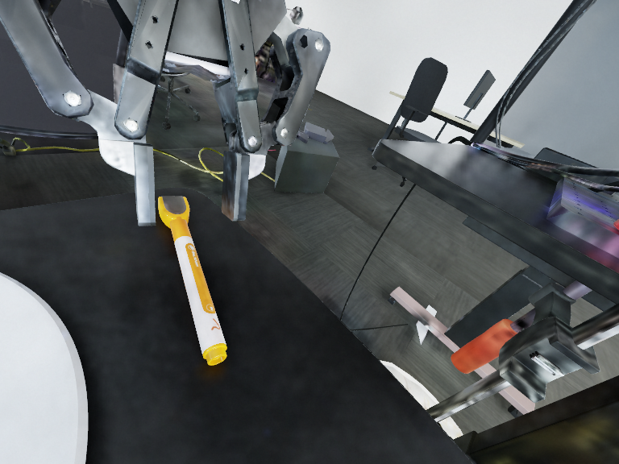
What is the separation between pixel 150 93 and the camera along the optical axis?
0.315ft

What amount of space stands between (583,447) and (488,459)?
9.9 centimetres

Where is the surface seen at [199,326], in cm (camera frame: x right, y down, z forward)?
(-5.0, 4.2, 10.9)

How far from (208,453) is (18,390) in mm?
63

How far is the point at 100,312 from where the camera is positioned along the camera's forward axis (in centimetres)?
10.4

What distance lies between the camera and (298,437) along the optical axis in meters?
0.100

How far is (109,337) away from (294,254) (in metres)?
1.201

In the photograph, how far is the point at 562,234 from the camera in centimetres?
20.0

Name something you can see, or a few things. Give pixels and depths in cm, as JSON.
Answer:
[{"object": "marker", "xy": [209, 352], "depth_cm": 10.2}, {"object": "dark grey box", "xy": [308, 167], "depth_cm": 174.9}]

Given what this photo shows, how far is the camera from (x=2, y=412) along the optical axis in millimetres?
65

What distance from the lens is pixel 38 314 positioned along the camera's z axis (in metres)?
0.082

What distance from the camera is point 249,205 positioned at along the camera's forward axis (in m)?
1.487

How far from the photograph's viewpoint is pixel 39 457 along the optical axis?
60mm

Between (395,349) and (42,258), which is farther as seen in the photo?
(395,349)

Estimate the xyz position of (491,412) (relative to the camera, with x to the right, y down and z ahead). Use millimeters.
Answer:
(653, 667, 1019)

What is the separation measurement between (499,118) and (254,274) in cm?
78.6

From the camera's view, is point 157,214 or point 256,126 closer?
point 256,126

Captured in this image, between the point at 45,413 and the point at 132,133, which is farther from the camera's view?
the point at 132,133
